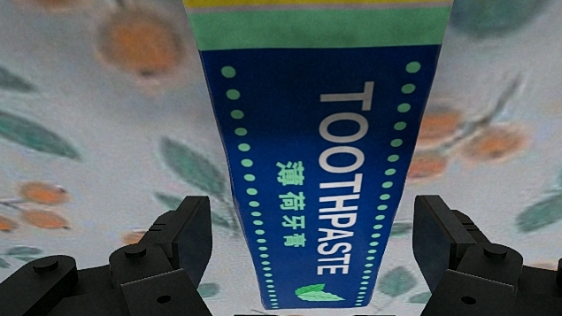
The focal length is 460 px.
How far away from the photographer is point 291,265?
17.8 centimetres

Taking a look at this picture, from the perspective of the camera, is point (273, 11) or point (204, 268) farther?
point (204, 268)

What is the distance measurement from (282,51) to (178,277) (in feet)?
0.16

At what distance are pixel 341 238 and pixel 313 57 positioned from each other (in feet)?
0.27

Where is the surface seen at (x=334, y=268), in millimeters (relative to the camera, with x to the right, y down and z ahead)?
(21, 44, 182)

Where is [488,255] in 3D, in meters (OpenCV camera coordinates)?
(0.048, 0.022, 0.103)

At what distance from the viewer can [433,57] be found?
0.309 ft

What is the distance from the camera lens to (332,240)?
0.16m

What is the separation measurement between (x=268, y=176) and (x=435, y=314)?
0.209ft

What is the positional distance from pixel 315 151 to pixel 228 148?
2.3 cm

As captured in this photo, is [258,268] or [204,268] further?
[258,268]

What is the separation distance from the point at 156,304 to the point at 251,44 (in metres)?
0.05

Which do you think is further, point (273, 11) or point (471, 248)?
point (471, 248)

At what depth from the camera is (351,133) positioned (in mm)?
114

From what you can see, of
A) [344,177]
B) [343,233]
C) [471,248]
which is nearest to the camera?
[471,248]

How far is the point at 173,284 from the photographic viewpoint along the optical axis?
8.7 cm

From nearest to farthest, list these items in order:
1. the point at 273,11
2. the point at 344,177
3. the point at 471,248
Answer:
the point at 273,11, the point at 471,248, the point at 344,177

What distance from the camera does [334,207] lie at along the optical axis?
14.2 centimetres

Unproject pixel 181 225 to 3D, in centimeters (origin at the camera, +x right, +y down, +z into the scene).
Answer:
(-2.7, 1.9, 12.7)

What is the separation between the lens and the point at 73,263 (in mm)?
106

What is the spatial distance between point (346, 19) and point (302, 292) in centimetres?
14.7

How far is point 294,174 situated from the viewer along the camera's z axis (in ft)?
0.42

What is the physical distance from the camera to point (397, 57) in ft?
0.31
